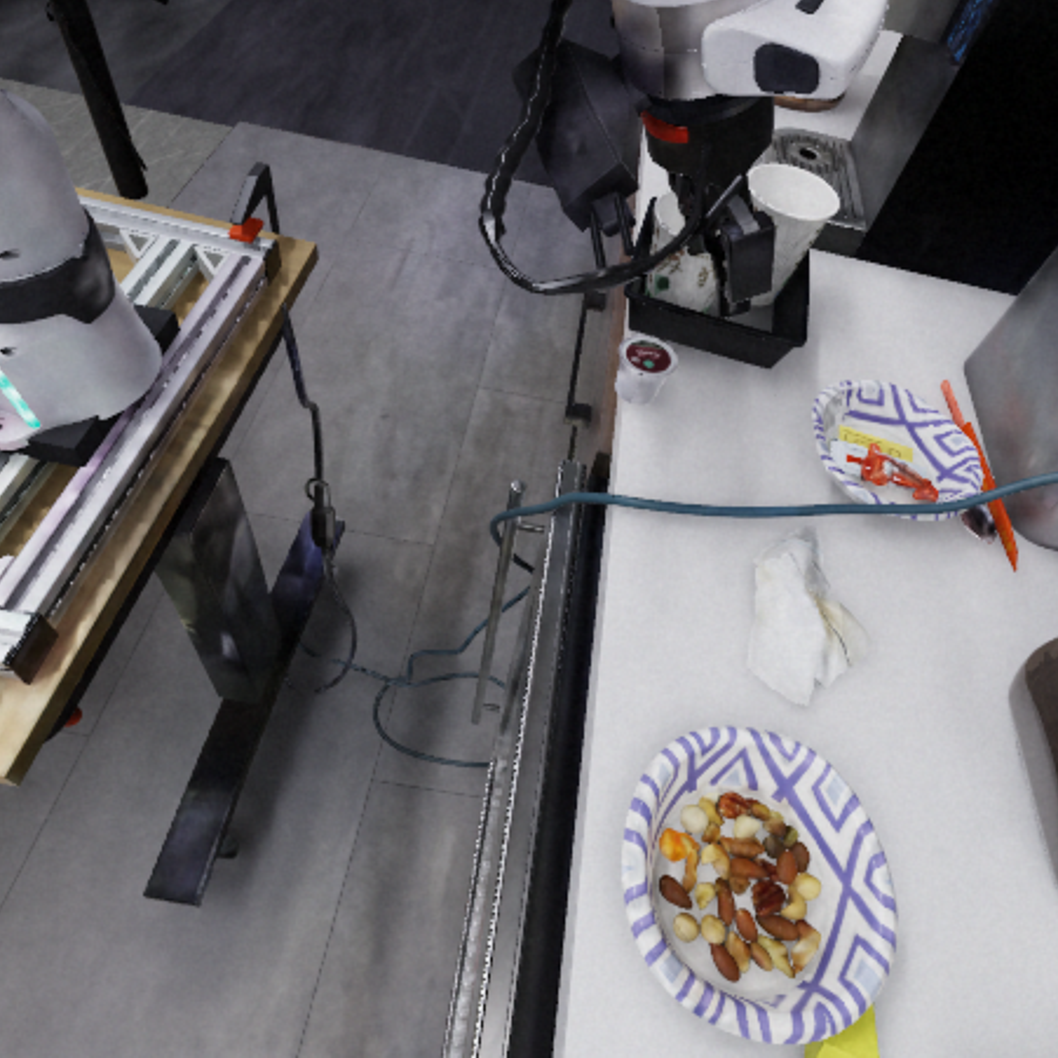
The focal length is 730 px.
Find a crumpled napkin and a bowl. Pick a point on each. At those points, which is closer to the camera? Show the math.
Crumpled napkin: at (777, 636), depth ≈ 51.3 cm
Bowl: at (822, 995), depth ≈ 37.3 cm
Depths: 37.3 < 51.3
Closer to the camera: bowl
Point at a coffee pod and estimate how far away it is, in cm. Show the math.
Location: (636, 362)
Edge pixels: (642, 405), (650, 338)
Size in the image = √((650 − 642)² + (405 − 338)²) = 67 px
Real size ≈ 5.9 cm
Distance from the camera = focal length × real size / size in the image = 730 × 5.9 / 67 = 64.3 cm
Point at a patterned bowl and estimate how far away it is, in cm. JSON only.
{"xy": [927, 423], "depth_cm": 65.6}
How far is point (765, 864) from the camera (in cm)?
42.4
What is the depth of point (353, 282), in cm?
193.3
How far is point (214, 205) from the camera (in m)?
2.03
